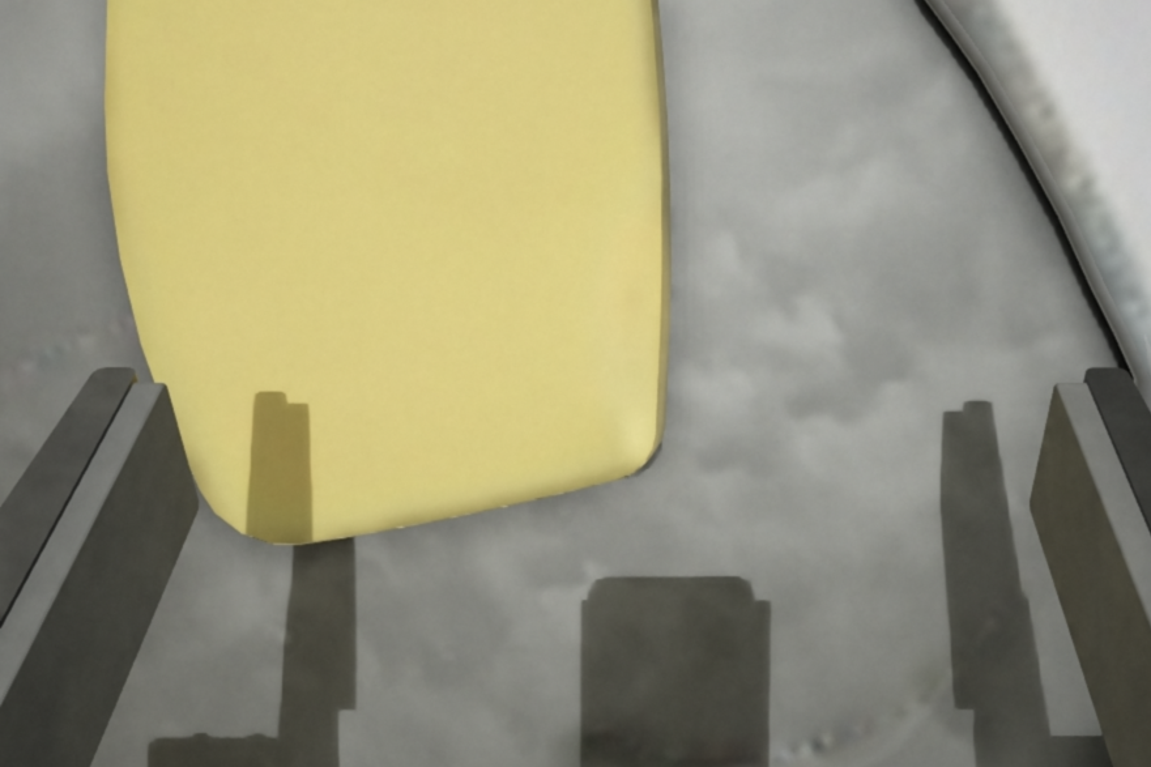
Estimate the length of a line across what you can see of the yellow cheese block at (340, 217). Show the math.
Physical size: about 7.6 cm
Endpoints: (119, 247), (670, 175)
Apparent size = sqrt((670 - 119)^2 + (247 - 175)^2) = 556 px
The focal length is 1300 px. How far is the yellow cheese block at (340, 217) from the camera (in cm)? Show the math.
Distance from the camera = focal length * physical size / apparent size = 1300 * 7.6 / 556 = 17.8 cm
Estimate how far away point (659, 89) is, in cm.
18.3
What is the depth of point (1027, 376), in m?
0.206
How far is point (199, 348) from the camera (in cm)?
18.0
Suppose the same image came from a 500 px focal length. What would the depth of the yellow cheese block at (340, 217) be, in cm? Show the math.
Distance from the camera = focal length * physical size / apparent size = 500 * 7.6 / 556 = 6.8 cm
